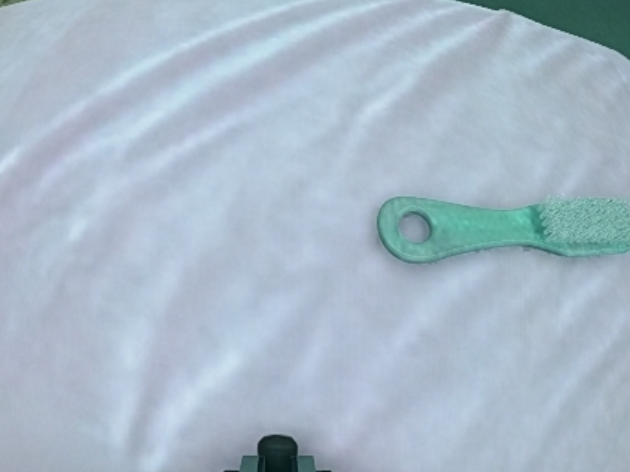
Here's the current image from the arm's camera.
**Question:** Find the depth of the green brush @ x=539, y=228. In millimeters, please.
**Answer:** 179 millimeters

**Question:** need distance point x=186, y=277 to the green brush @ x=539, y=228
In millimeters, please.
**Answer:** 170 millimeters

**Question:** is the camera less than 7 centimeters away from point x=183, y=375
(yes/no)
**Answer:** No

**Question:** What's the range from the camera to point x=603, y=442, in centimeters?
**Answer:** 14.2 centimeters

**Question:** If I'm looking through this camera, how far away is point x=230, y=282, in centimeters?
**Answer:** 16.1 centimeters

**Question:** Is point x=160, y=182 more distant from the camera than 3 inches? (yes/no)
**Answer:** Yes

